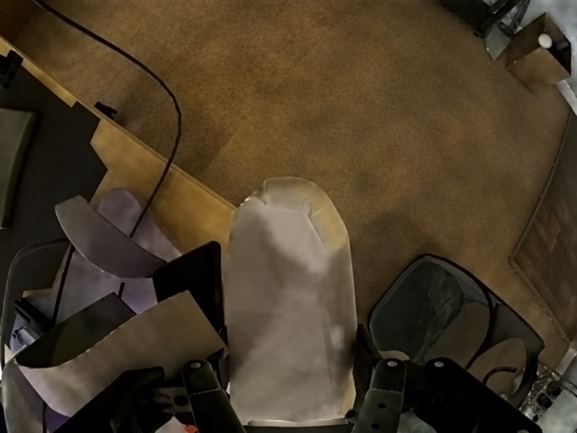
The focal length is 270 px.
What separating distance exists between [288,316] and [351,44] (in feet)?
3.805

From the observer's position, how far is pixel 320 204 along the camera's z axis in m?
0.110

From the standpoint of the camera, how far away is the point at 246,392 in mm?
113

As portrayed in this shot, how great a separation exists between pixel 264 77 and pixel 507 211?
4.080 ft

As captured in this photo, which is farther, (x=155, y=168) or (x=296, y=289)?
(x=155, y=168)

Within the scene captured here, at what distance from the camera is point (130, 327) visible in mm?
83

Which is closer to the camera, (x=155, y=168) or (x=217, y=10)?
(x=155, y=168)

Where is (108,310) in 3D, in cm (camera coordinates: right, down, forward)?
(-12.8, 6.7, 15.3)

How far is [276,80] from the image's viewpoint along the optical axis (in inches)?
37.79

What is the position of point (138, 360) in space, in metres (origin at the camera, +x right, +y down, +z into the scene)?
(-0.057, 0.054, 0.080)

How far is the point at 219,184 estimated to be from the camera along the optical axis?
987 mm

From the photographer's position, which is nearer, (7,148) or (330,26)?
(7,148)

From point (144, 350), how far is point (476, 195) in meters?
1.257

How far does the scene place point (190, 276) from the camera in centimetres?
11.7

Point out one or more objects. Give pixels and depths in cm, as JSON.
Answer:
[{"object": "folded stand", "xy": [516, 21], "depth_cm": 77.6}, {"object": "flat polygonal panel", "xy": [493, 42], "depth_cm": 91.1}, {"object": "open carton", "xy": [540, 58], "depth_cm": 69.6}, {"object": "white rounded box", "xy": [282, 366], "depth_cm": 11.2}]

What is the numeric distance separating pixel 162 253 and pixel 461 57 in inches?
55.79

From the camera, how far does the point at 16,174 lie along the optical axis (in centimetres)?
23.7

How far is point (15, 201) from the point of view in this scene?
245 mm
